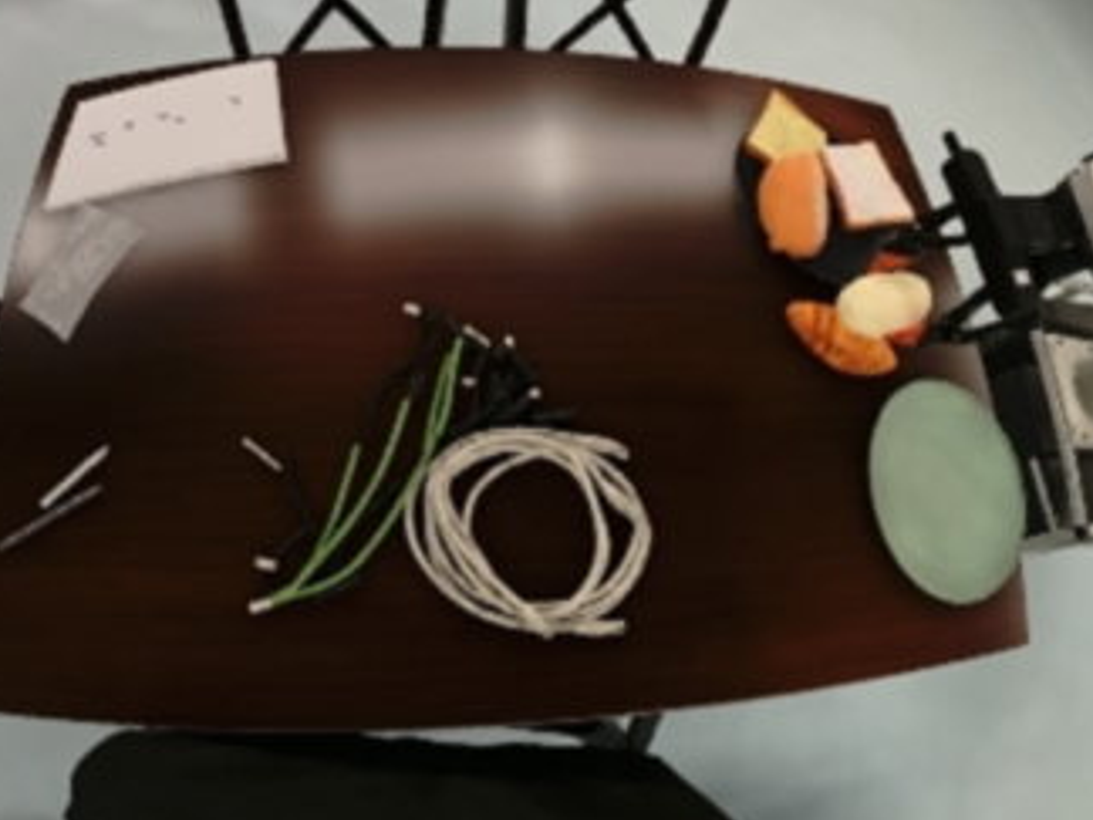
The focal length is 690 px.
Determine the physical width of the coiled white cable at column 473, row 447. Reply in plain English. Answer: roughly 22.4 cm
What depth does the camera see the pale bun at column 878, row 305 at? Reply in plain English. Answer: Estimated at 57.2 cm.
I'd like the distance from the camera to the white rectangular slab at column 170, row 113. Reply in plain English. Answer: Somewhere near 71.5 cm.
